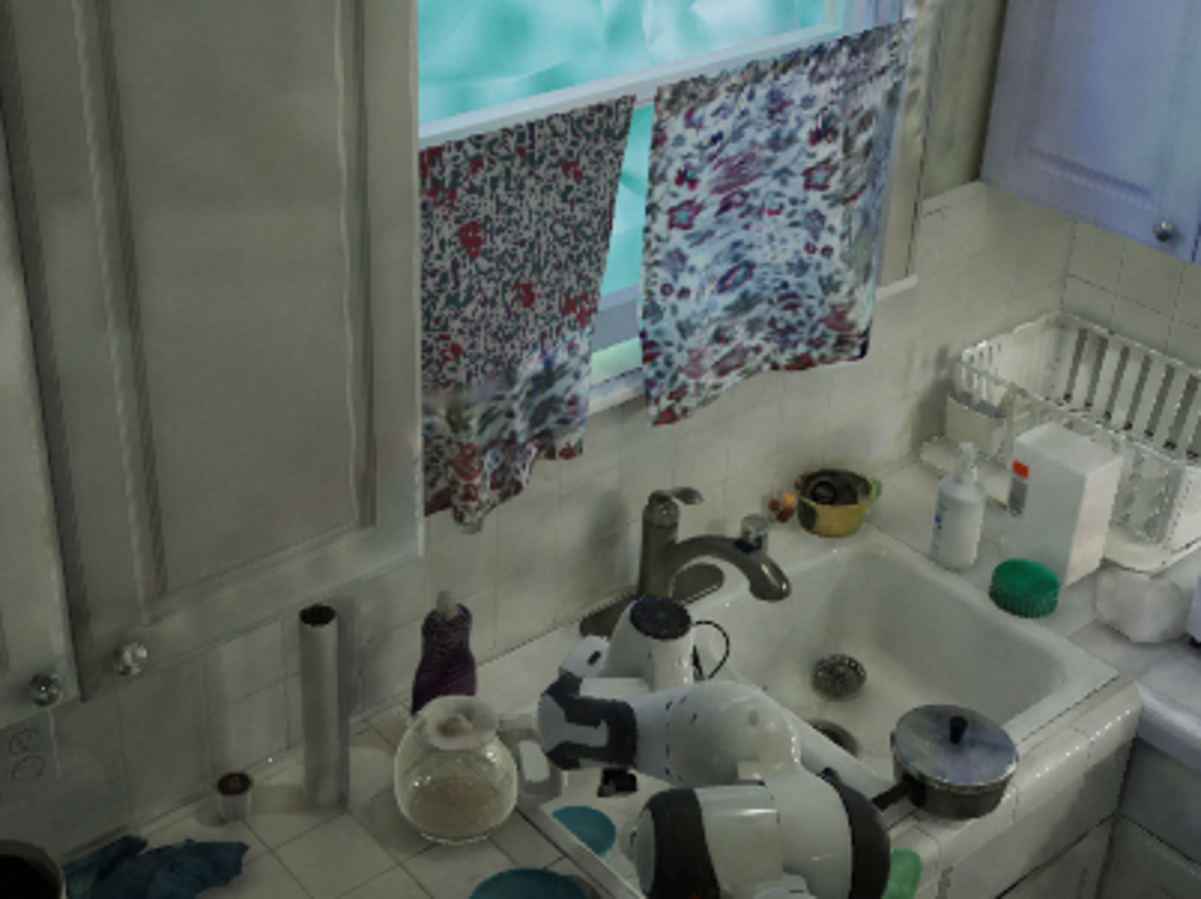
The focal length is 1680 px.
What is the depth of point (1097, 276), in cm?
293.0
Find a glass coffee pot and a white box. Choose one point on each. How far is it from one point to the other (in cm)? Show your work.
Glass coffee pot: pixel (446, 775), depth ≈ 198.8 cm
White box: pixel (1071, 539), depth ≈ 249.7 cm
Gap in the image plane ≈ 92.4 cm
Depth gap = 249.7 - 198.8 = 50.9 cm
Straight-line distance = √(gap in the image plane² + depth gap²) = √(92.4² + 50.9²) = 105.5 cm
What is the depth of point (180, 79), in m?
1.348
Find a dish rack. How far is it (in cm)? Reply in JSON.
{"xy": [1196, 491], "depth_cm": 254.8}
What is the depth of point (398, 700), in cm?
227.8
